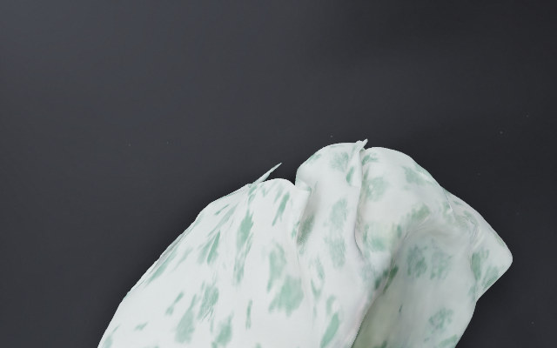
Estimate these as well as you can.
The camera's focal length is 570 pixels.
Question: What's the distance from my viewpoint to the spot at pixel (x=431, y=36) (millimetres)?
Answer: 346 millimeters

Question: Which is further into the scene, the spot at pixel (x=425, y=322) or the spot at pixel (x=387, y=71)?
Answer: the spot at pixel (x=387, y=71)

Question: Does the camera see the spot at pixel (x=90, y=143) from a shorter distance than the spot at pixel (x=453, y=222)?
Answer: no

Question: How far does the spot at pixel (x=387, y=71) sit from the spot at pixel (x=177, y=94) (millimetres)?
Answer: 127 millimeters

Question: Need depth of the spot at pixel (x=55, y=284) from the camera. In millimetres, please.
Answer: 299 millimeters

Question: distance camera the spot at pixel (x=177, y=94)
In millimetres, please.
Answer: 341 millimeters

